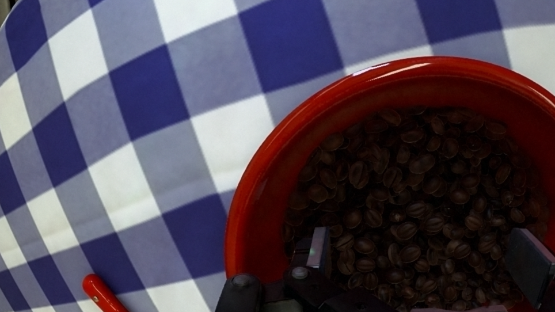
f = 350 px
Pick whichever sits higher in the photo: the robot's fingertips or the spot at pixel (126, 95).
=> In the photo, the spot at pixel (126, 95) appears higher than the robot's fingertips.
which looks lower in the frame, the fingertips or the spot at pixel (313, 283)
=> The spot at pixel (313, 283) is lower in the frame.
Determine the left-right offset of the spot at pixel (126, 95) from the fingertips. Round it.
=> 15 centimetres left.
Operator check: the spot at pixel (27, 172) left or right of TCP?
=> Left.
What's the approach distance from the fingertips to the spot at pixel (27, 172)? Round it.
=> About 1 centimetre.
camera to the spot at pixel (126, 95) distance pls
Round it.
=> About 16 centimetres.
